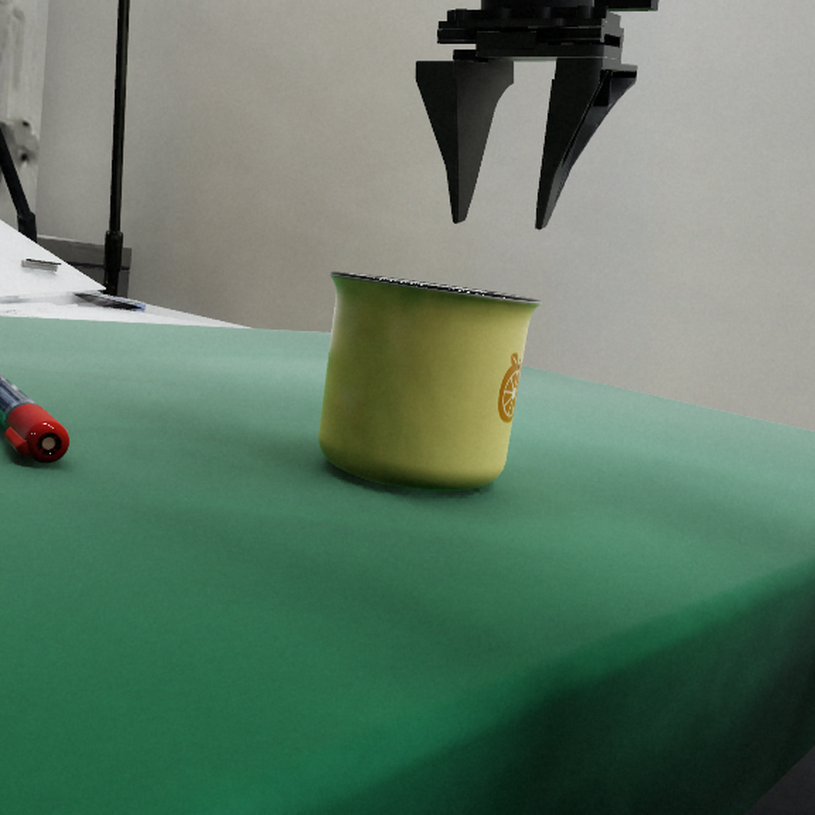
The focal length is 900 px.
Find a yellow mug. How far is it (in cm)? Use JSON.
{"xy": [429, 406], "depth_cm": 37.2}
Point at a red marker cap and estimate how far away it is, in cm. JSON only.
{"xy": [27, 425], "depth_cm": 34.5}
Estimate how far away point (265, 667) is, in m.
0.202
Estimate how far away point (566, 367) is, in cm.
171.7
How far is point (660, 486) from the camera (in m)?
0.470
